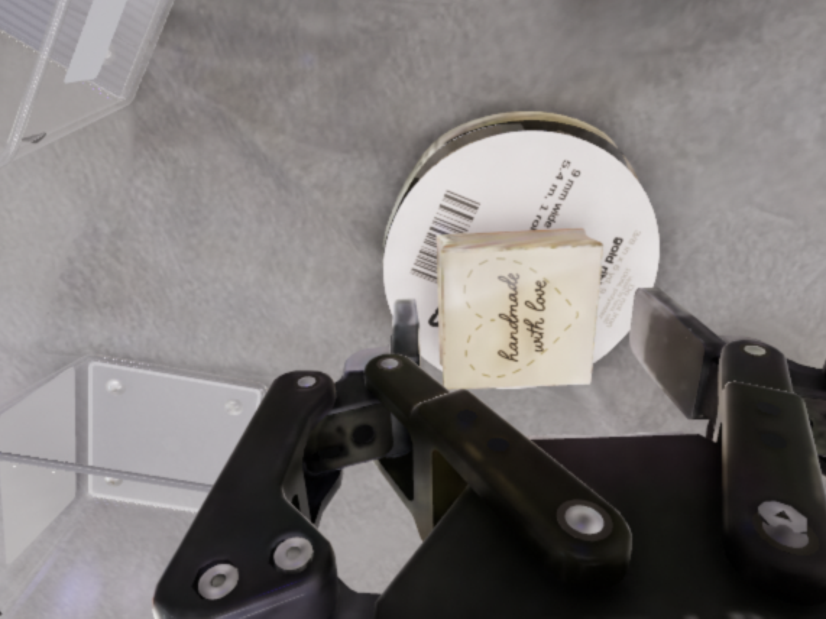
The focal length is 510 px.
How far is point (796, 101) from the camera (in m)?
0.188
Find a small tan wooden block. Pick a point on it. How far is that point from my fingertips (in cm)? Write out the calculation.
Where the fingertips would meet: pixel (520, 313), depth: about 16.9 cm
Small tan wooden block: pixel (531, 287), depth: about 16.4 cm
Forward = object depth - fingertip depth = 16.4 - 16.9 = -0.5 cm
Right of the fingertips: about 0.2 cm
Down from the fingertips: about -0.9 cm
Straight-line distance = sqrt(forward^2 + right^2 + down^2) = sqrt((-0.5)^2 + 0.2^2 + (-0.9)^2) = 1.0 cm
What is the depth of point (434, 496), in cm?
9.7
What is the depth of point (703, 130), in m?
0.191
